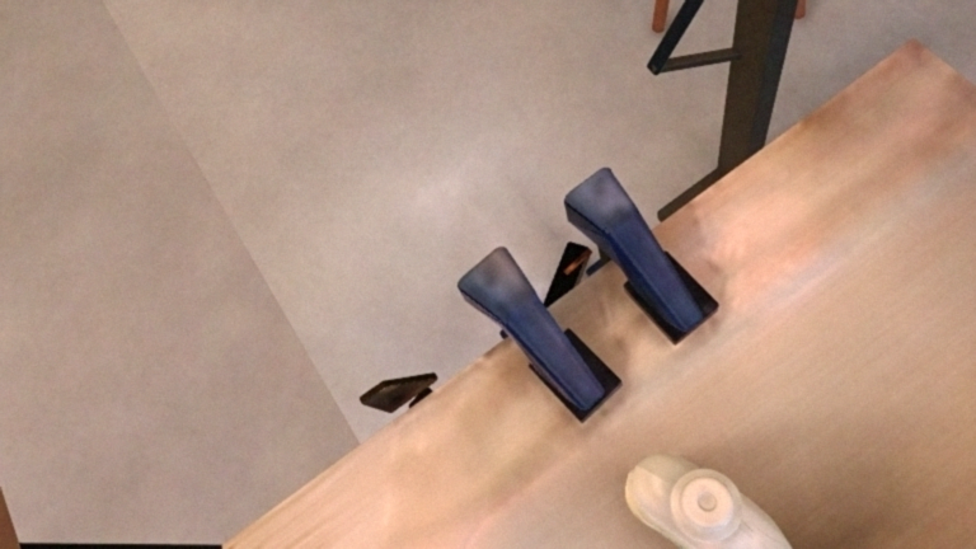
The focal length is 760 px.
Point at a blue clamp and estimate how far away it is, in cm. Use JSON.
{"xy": [644, 259], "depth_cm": 29.7}
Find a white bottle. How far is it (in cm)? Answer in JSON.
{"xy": [699, 519], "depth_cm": 20.5}
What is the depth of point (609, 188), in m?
0.302
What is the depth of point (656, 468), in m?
0.229
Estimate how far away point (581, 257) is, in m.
0.322
